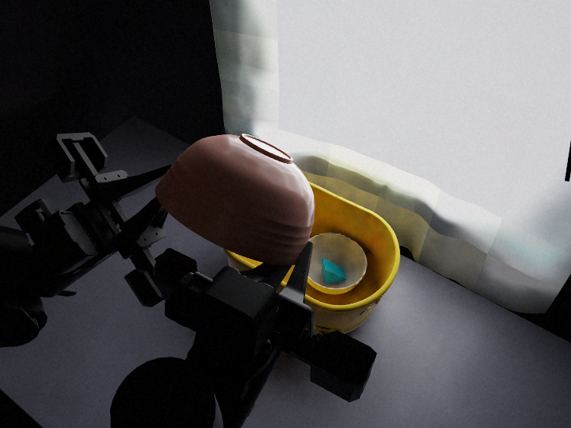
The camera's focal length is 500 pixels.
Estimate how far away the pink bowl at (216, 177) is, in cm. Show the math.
Physical span ≈ 13.0 cm
Edges: (175, 160), (311, 228)
Span in the image = √((311 - 175)² + (228 - 160)²) = 152 px
Depth = focal length × physical span / span in the image = 500 × 13.0 / 152 = 42.8 cm
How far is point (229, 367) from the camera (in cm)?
34.9
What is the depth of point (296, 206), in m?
0.404
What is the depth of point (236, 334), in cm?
32.9
